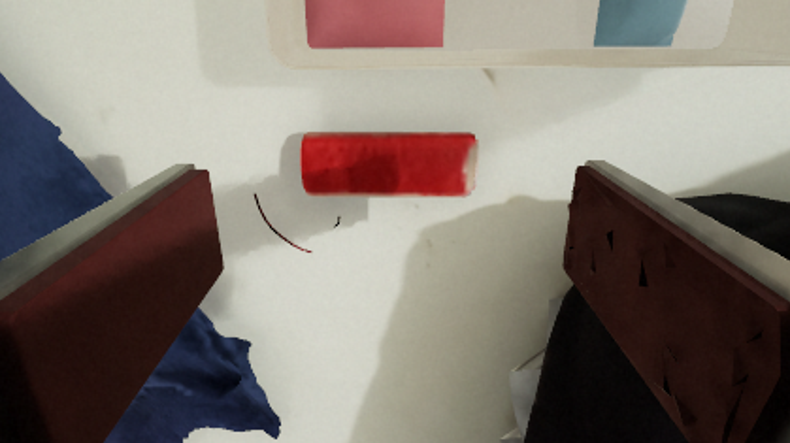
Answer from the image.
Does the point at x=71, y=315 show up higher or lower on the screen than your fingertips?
In the image, the point at x=71, y=315 appears lower than the fingertips.
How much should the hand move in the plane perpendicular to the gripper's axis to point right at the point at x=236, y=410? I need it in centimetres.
The gripper is lined up with the point at x=236, y=410 once it moves 5.5 cm to the left and 9.4 cm down.
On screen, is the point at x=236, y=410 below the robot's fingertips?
Yes.
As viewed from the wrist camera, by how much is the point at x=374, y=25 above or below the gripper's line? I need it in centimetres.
In the gripper's frame, the point at x=374, y=25 sits relative to its pointing line, up or down, at 3.5 cm up.
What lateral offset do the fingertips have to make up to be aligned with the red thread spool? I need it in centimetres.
For the fingers to line up with the red thread spool, the hand should shift 0.4 cm to the left.
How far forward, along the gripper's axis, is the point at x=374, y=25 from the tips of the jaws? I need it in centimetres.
Counting only the direction the gripper points, the point at x=374, y=25 is ahead of the jaw tips by 4.1 cm.
